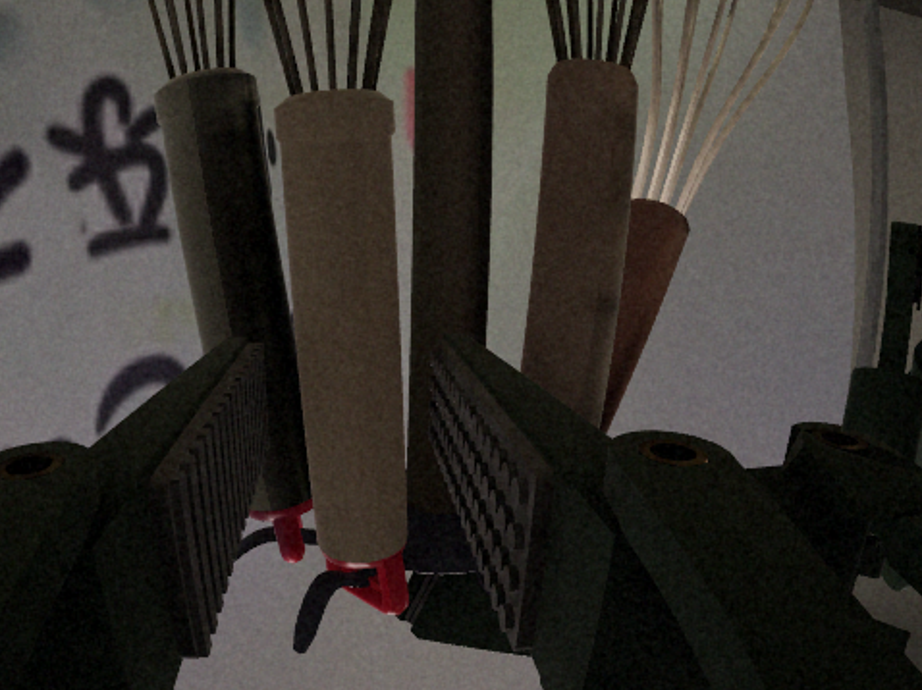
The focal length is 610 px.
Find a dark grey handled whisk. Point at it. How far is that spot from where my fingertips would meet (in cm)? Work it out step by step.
Where the fingertips would meet: at (347, 395), depth ≈ 12.0 cm
Dark grey handled whisk: at (230, 214), depth ≈ 12.3 cm
Ahead = object depth − fingertip depth = 12.3 − 12.0 = 0.3 cm
Right of the fingertips ≈ -2.5 cm
Down from the fingertips ≈ -3.8 cm
Distance = √(ahead² + right² + down²) = √(0.3² + (-2.5)² + (-3.8)²) = 4.6 cm
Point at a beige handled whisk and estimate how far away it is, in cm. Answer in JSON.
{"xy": [369, 494], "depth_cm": 12.3}
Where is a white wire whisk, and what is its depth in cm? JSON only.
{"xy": [650, 255], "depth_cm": 14.5}
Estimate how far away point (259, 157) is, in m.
0.13
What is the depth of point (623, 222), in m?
0.12
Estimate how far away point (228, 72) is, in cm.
11.5
